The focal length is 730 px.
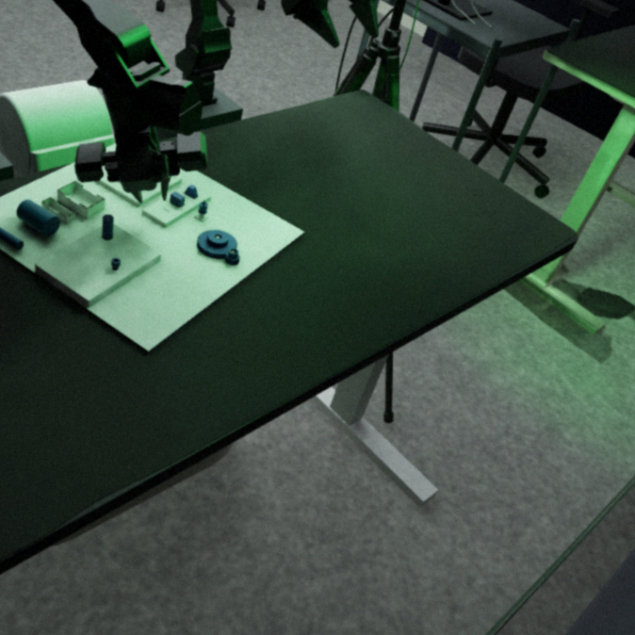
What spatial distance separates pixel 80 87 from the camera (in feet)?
4.586

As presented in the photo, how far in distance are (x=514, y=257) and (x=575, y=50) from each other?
4.262ft

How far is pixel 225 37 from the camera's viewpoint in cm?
138.3

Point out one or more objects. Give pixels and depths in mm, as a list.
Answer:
- table [625,78]: 2212 mm
- thick blue cylinder [34,219]: 1054 mm
- light stand [390,77]: 1632 mm

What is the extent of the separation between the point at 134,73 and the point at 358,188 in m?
0.550

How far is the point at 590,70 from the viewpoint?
2.205 m

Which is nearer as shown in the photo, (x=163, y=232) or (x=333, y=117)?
(x=163, y=232)

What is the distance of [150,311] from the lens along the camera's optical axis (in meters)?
1.006

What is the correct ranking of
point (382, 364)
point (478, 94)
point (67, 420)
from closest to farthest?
point (67, 420) → point (382, 364) → point (478, 94)

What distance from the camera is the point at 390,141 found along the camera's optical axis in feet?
4.993

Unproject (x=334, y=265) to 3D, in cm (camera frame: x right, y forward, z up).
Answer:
(2.8, 118.3, 8.4)

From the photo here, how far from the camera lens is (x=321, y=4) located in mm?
1085

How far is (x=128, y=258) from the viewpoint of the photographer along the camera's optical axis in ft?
3.458

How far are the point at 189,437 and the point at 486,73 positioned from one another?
162.3 cm

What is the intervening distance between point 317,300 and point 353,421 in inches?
37.71

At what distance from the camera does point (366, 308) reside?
3.683 ft

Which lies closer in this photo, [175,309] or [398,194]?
[175,309]

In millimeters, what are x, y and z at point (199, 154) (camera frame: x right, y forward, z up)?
(-166, 1023, 229)
